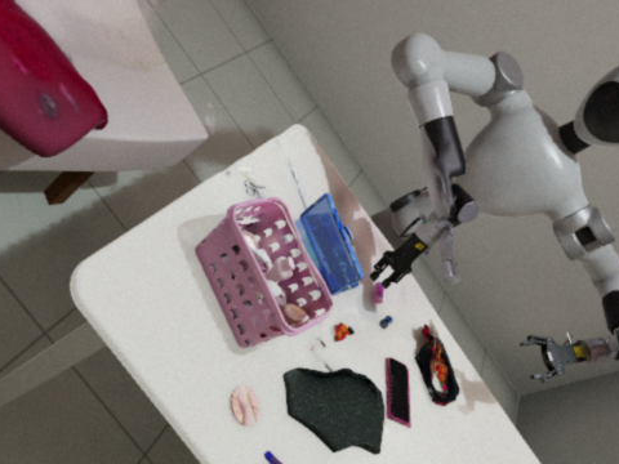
the pink disc located at (240, 395) z distance from camera (m) = 0.99
viewer distance to the pink plastic basket located at (268, 217) (m) = 1.13
the patterned cloth located at (428, 356) z-depth (m) = 1.46
